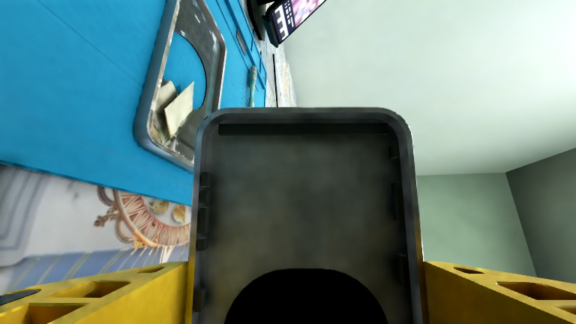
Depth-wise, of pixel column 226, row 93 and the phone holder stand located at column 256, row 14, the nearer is pixel column 226, row 93.
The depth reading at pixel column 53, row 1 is 0.094 metres.
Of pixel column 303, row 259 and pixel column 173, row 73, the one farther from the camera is pixel column 173, row 73.
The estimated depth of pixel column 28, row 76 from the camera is 0.084 metres.
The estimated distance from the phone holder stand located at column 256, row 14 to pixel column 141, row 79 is 0.320 metres.
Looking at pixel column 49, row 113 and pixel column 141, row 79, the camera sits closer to pixel column 49, row 113.
